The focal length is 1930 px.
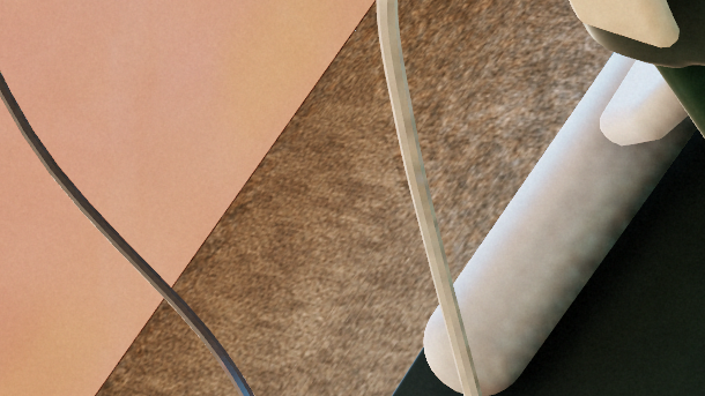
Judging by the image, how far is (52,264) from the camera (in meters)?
1.930

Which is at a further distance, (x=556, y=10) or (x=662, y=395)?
(x=556, y=10)

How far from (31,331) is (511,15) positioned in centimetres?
58.5

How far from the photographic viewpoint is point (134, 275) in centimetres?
199.6

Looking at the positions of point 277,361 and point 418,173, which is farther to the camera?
point 277,361

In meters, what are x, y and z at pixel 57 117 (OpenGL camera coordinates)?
(-0.290, 0.080, -1.913)

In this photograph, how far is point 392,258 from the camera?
1.857 metres

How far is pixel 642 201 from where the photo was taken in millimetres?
556

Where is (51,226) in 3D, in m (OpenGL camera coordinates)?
(-0.297, -0.028, -1.924)

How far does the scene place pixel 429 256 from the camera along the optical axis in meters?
0.453

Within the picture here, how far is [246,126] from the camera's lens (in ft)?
6.784

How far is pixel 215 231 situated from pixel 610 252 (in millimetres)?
1506

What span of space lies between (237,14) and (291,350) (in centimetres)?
39.4

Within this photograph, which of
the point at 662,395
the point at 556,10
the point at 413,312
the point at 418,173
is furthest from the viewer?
the point at 556,10

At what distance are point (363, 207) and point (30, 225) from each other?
32.7 cm

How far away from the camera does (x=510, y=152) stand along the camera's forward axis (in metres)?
1.857

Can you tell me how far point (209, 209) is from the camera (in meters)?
2.049

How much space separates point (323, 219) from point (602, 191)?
141.9 centimetres

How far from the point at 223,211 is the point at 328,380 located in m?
0.330

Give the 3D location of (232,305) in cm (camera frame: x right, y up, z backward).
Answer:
(-12.0, -10.8, -195.3)

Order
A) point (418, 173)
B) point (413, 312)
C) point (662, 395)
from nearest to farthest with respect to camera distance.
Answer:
point (418, 173), point (662, 395), point (413, 312)

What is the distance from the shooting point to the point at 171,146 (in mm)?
2007

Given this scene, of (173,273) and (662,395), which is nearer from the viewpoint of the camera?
(662,395)
